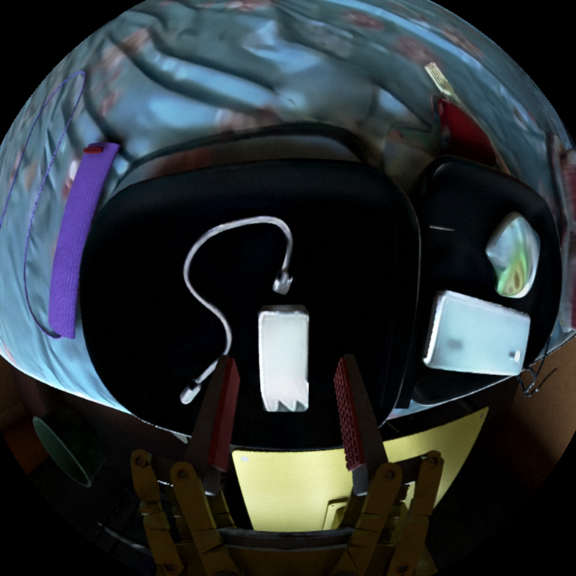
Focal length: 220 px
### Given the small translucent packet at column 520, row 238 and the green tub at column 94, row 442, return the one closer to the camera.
Pretty sure it's the small translucent packet.

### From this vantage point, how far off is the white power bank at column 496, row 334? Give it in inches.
Its depth is about 5.1 in.

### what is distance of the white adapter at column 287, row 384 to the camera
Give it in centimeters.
It's 13.5 cm away.

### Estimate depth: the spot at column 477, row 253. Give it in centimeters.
14.3 cm, roughly.

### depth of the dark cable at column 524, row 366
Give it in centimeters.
Looks like 12.6 cm.

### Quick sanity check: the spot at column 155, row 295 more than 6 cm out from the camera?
Yes.

